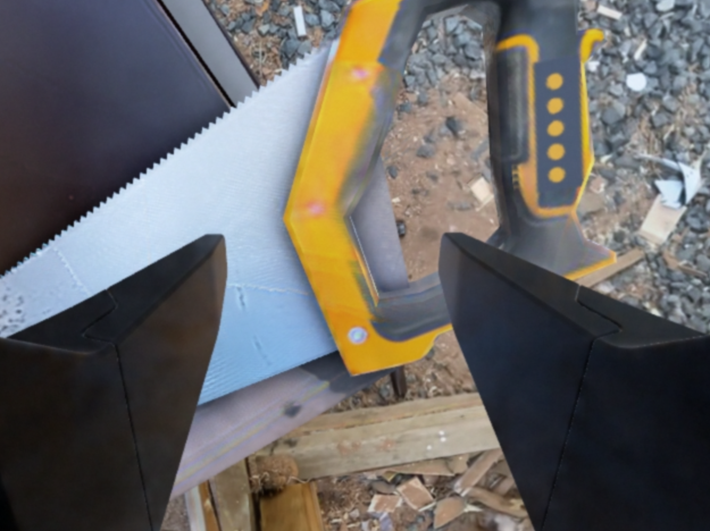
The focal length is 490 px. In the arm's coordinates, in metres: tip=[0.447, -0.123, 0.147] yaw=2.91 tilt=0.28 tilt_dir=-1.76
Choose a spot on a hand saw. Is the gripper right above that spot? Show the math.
Hand saw: at (291, 285)
Where the gripper would land: (323, 207)
Offset right in the picture ~ -0.014 m
Offset up in the picture ~ -0.036 m
Picture right, in the arm's axes = (cos(yaw), sin(yaw)) = (cos(2.91), sin(2.91)) = (-0.973, 0.230)
Picture up, in the arm's axes = (-sin(yaw), cos(yaw)) = (-0.230, -0.973)
Move = offset right * picture right + offset up * picture up = -0.014 * (-0.973, 0.230) + (-0.036) * (-0.230, -0.973) = (0.022, 0.032) m
Target = tip + move = (0.447, -0.123) + (0.022, 0.032) = (0.469, -0.091) m
Length of the move = sqrt(0.022**2 + 0.032**2) = 0.039 m
Lined up (within 0.02 m)? 0.039 >= 0.02, so no
